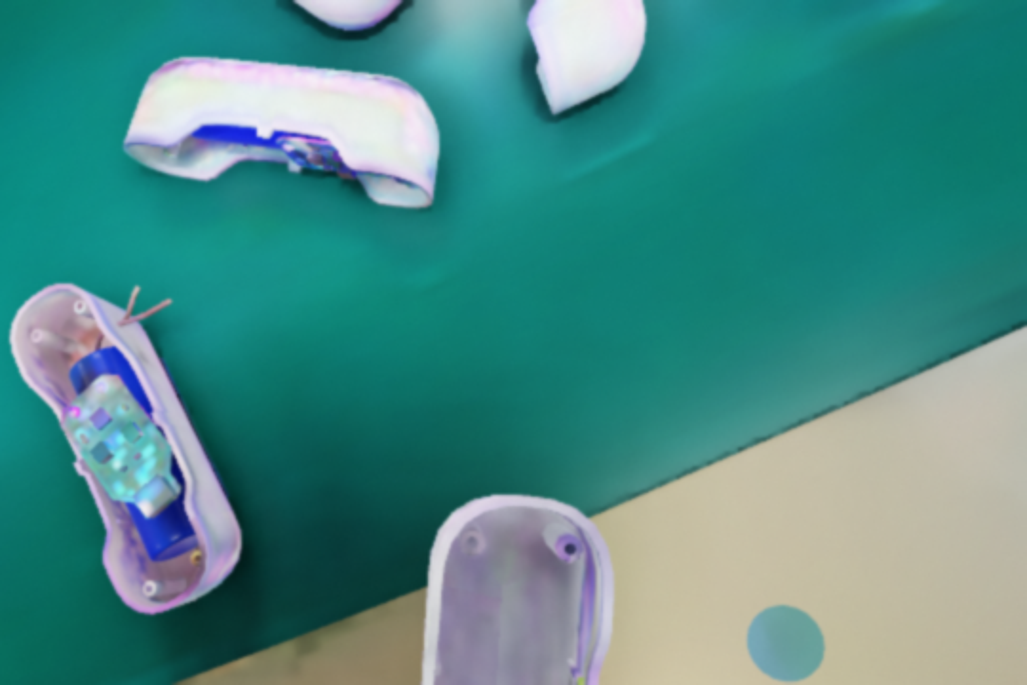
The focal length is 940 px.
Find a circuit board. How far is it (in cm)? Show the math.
Pixel: (115, 450)
Edge pixels: (93, 472), (155, 425)
Span in the image = sqrt((155 - 93)**2 + (472 - 425)**2) = 78 px
Real span ~ 2.1 cm
Depth = focal length * real span / span in the image = 940 * 2.1 / 78 = 25.3 cm
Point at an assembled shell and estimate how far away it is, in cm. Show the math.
Pixel: (238, 107)
Edge pixels: (137, 107), (439, 147)
Span in the image = sqrt((439 - 137)**2 + (147 - 107)**2) = 305 px
Real span ~ 8.8 cm
Depth = focal length * real span / span in the image = 940 * 8.8 / 305 = 27.1 cm
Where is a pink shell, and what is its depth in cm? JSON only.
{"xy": [69, 314], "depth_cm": 26.8}
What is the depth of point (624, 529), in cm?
23.0
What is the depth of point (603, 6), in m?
0.243
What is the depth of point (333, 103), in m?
0.253
